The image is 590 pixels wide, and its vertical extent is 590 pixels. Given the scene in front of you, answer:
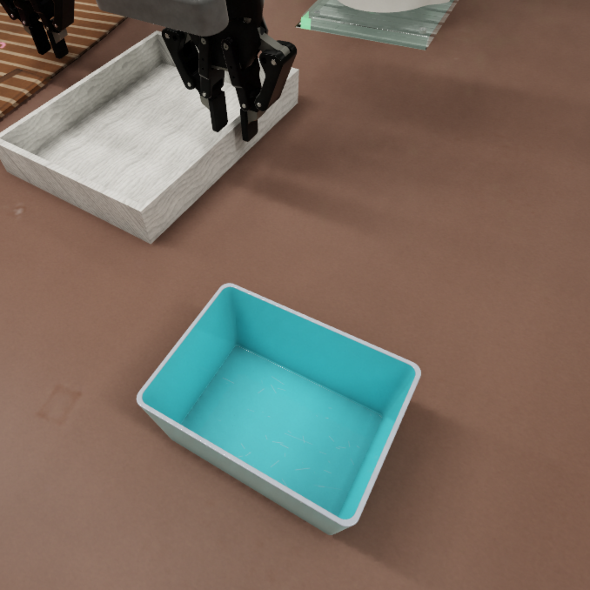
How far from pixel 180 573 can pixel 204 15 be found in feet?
1.211

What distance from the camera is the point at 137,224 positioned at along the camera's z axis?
1.443 feet

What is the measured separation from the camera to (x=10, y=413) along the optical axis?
340mm

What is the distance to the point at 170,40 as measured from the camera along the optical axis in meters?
0.449

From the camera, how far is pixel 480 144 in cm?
55.8

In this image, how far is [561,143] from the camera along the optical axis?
0.560 metres

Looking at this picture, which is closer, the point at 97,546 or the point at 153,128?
the point at 97,546

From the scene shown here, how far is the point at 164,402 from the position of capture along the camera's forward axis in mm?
308

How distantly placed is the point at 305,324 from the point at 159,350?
0.135 metres

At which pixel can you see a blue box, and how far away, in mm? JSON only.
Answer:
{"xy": [296, 383], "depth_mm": 365}

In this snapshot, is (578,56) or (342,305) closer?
(342,305)

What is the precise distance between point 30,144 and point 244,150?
252 mm

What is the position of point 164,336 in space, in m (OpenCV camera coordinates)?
(-0.113, 0.035, 0.389)

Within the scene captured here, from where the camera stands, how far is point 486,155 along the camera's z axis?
54.6cm

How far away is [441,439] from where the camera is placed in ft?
1.137

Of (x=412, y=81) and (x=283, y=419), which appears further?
(x=412, y=81)

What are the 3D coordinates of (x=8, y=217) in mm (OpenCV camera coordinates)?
(-308, -84, 472)

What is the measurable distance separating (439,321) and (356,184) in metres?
0.183
